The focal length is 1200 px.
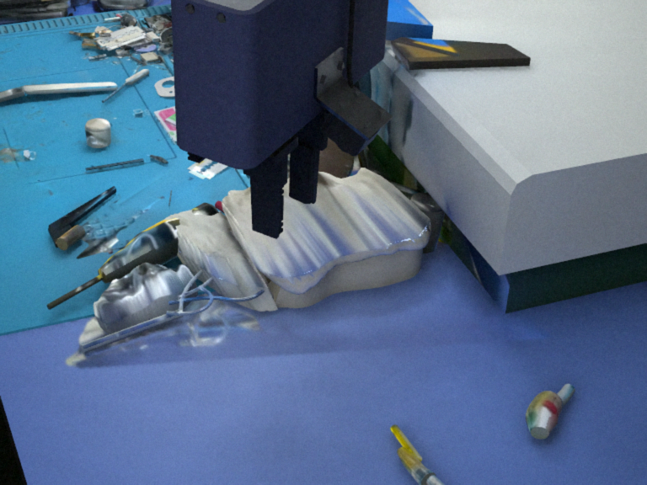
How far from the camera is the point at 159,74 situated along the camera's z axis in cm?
99.6

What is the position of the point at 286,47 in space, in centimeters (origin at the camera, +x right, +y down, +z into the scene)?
(-1.8, -9.3, 57.4)

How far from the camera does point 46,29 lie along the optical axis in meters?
1.056

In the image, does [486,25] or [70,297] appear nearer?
[70,297]

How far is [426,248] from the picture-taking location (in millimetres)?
796

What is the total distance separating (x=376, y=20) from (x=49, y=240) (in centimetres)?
27.8

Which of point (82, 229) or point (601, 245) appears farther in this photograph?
point (82, 229)

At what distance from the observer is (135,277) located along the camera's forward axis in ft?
2.419

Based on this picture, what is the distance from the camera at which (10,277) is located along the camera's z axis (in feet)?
2.494

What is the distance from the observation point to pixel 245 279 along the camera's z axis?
0.740 meters

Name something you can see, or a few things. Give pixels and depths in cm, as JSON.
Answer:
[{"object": "syringe", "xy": [407, 456], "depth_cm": 63.2}, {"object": "black yellow handled screwdriver", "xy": [147, 247], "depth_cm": 75.3}, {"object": "bottle", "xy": [542, 418], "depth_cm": 65.0}, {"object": "flat tapered black slab", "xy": [441, 49], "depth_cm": 77.9}]

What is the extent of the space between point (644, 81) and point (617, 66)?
24 mm

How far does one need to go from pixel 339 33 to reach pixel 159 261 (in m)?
0.213

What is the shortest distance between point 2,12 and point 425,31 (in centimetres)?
44.9

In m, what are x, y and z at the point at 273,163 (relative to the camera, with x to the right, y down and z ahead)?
(-0.026, -0.040, 0.613)

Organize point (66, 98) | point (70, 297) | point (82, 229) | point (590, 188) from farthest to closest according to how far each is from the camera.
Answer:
point (66, 98), point (82, 229), point (70, 297), point (590, 188)

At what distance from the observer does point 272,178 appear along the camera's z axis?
2.116 feet

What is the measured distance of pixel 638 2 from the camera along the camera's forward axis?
867mm
